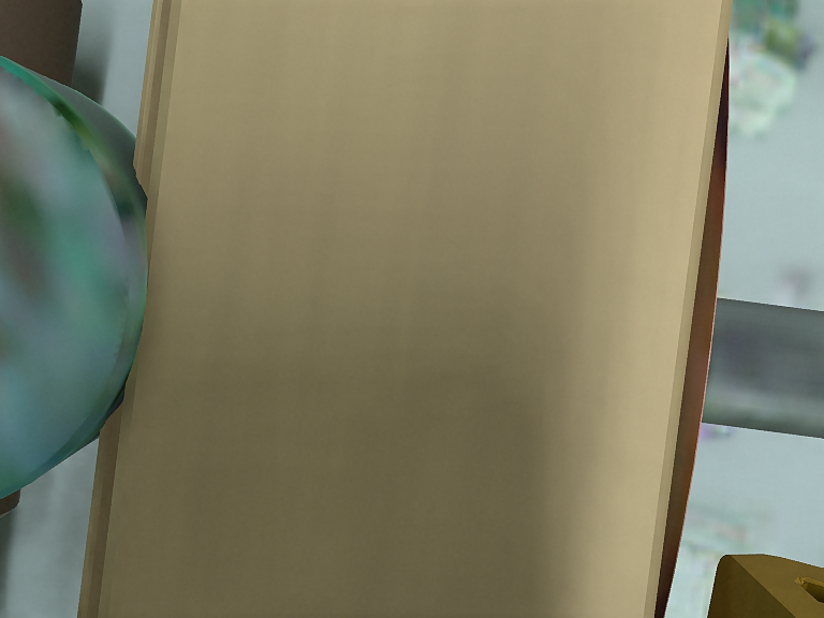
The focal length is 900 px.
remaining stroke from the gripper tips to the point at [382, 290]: 0.9 cm
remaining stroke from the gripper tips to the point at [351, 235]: 1.2 cm
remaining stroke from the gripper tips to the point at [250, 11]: 2.3 cm
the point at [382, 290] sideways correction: 0.3 cm to the right
